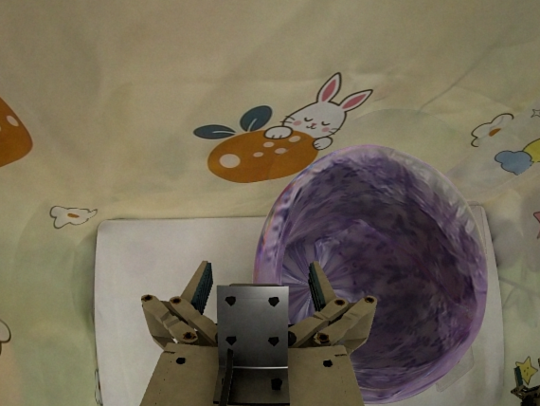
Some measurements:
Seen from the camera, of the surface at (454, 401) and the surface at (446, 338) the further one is the surface at (454, 401).
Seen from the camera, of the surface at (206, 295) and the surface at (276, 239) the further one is the surface at (276, 239).
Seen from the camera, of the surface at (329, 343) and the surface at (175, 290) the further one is the surface at (175, 290).
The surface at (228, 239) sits 52 cm from the camera.
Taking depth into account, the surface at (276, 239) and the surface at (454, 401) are 68 cm apart.
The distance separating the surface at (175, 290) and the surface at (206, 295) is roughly 33 cm.
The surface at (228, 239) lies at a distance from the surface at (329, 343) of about 41 cm.
